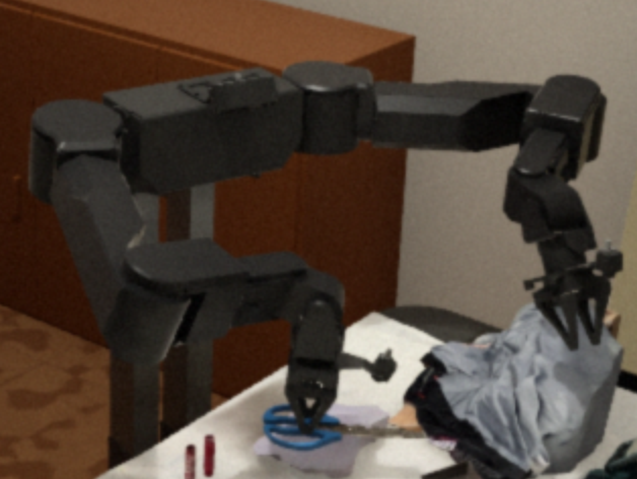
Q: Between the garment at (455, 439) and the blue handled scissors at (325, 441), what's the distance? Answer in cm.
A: ~22 centimetres
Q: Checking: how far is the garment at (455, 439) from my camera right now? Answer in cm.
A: ~222 centimetres
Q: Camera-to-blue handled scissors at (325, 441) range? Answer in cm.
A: ~210 centimetres
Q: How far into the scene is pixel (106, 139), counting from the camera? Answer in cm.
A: ~206 centimetres
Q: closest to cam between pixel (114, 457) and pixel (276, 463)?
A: pixel (276, 463)
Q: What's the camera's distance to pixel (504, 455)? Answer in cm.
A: ~218 centimetres
